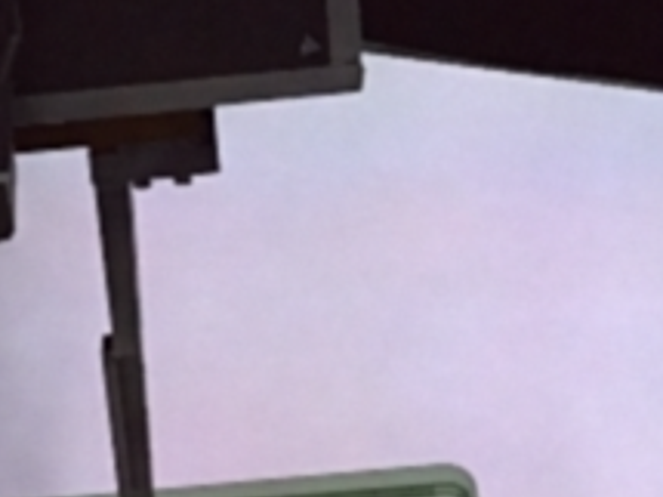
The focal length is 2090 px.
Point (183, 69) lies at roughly 40.3 centimetres from the camera.
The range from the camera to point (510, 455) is 55.7 centimetres.
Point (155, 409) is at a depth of 55.5 centimetres.
